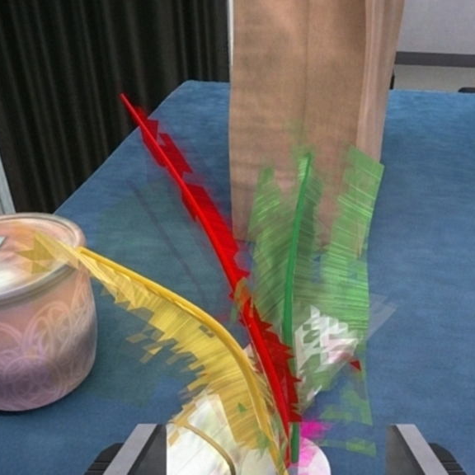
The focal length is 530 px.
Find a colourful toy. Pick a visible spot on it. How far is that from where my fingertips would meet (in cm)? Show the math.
Where the fingertips would meet: at (276, 461), depth ≈ 14.2 cm
Colourful toy: at (188, 268), depth ≈ 12.4 cm
Forward = object depth - fingertip depth = 12.4 - 14.2 = -1.8 cm
Right of the fingertips ≈ -2.0 cm
Down from the fingertips ≈ -5.3 cm
Total distance = √(forward² + right² + down²) = √((-1.8)² + (-2.0)² + (-5.3)²) = 5.9 cm
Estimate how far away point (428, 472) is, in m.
0.11
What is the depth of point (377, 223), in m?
0.48
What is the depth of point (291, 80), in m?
0.38
